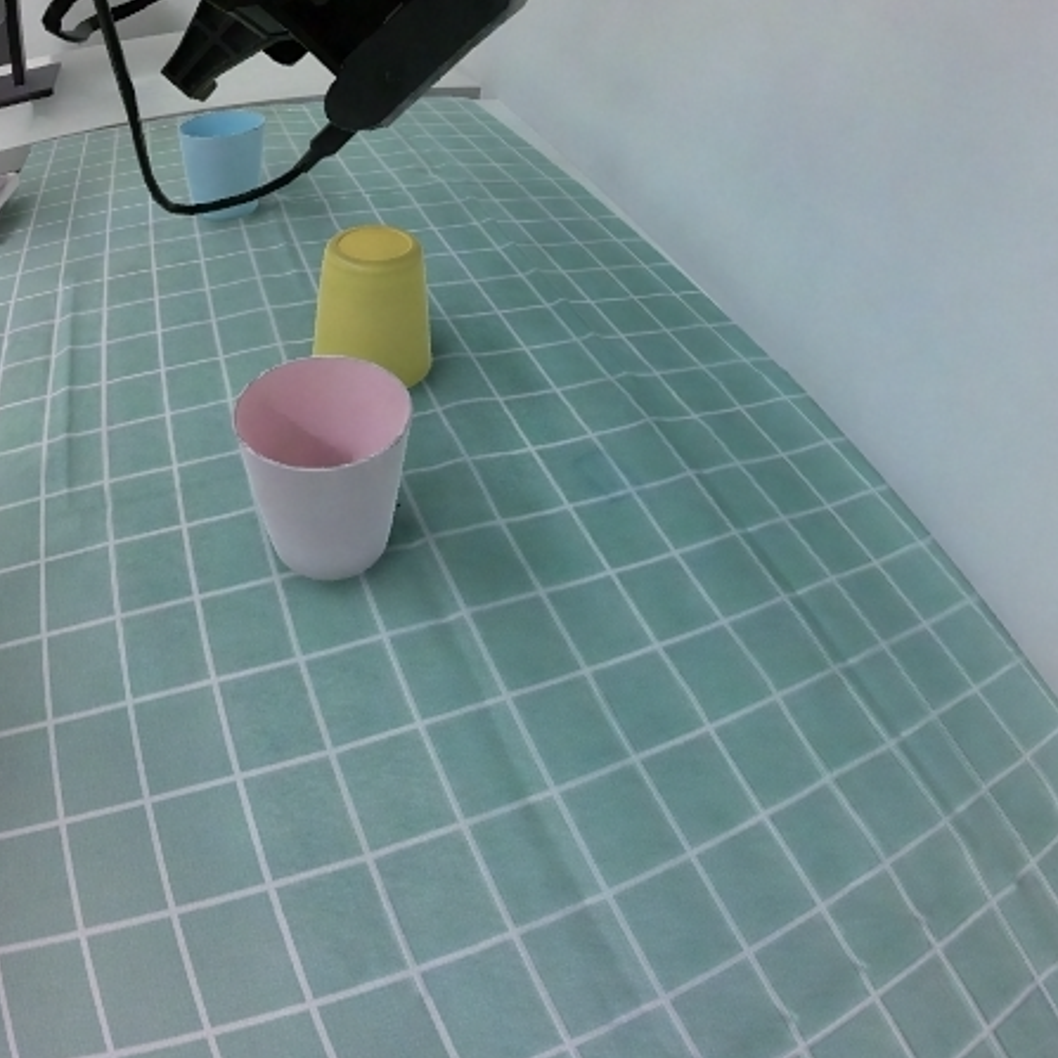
In camera coordinates, the pink cup seen at 332,431 has a depth of 35 cm.
A ruler laid along the pink cup seen at 332,431 would read about 10 cm.
